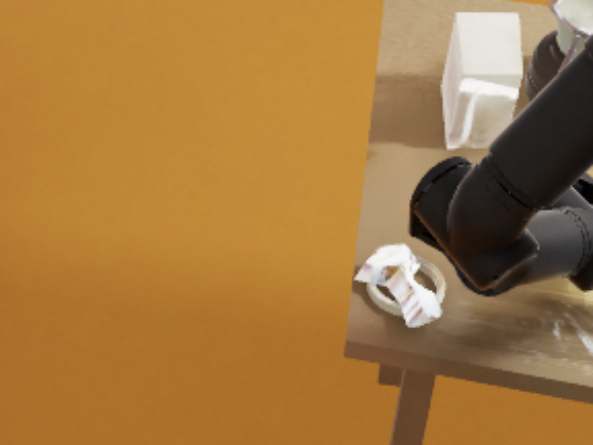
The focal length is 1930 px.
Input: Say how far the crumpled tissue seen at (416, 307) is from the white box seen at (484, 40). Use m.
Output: 0.42 m.
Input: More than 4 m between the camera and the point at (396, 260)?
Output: No.
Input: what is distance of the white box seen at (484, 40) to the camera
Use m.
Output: 2.54 m.
